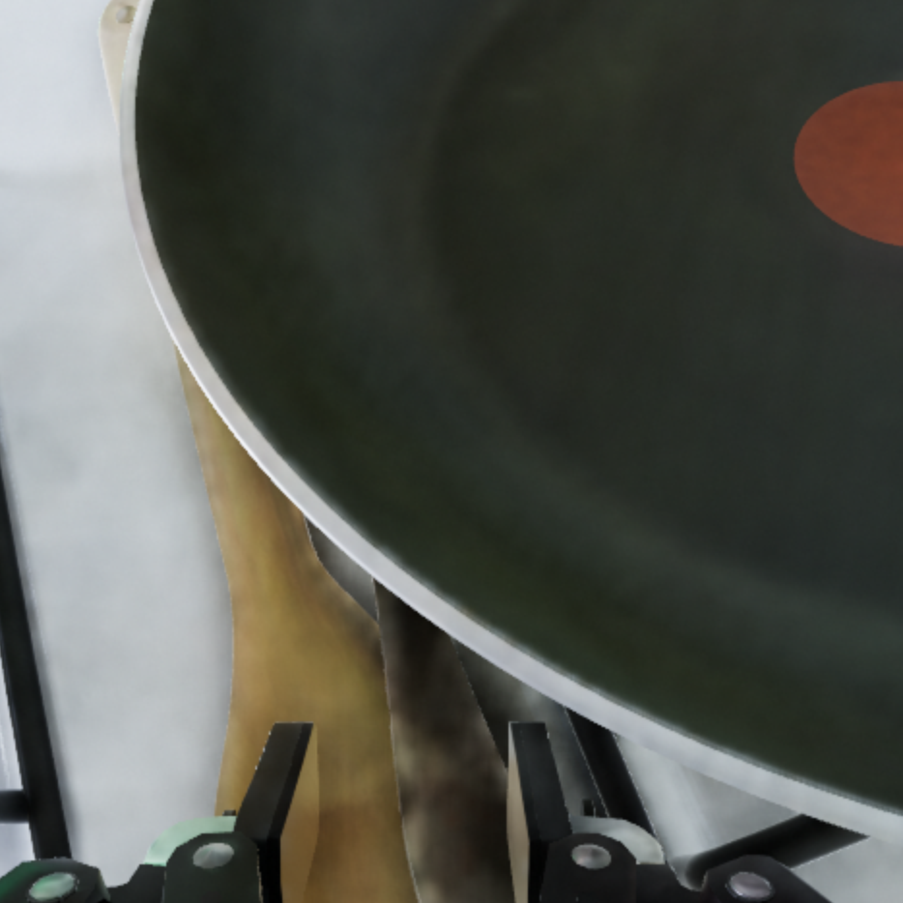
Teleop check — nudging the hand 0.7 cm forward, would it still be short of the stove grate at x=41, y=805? yep
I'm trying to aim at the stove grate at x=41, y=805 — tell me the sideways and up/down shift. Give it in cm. left by 7.5 cm, down by 1.7 cm
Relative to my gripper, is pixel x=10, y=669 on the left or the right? left
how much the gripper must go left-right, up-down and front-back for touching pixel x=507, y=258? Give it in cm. right by 1.7 cm, up by 8.9 cm, forward by 2.7 cm
